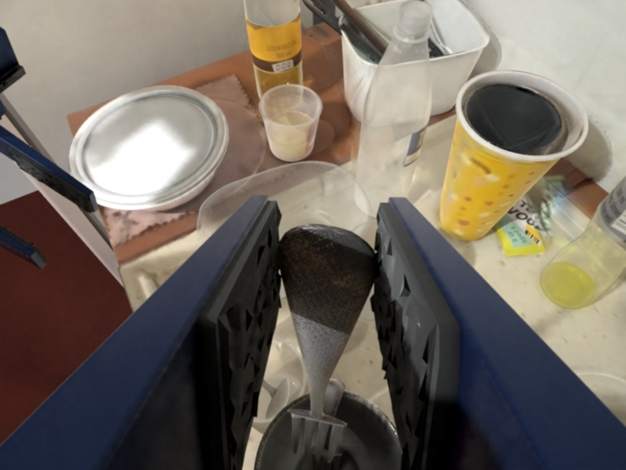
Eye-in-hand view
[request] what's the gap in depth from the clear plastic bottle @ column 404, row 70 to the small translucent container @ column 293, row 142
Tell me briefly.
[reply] 16.4 cm more distance.
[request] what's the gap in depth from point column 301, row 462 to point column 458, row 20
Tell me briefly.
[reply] 21.0 cm more distance.
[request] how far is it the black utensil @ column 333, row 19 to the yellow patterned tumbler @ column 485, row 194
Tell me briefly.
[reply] Straight line: 30.5 cm.
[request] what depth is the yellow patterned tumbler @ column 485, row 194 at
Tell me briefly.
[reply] Approximately 42.4 cm.
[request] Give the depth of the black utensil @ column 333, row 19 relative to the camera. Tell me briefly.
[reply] Roughly 54.4 cm.
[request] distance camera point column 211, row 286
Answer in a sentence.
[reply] That's 4.7 cm.
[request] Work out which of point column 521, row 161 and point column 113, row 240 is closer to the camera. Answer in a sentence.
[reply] Point column 521, row 161 is closer to the camera.
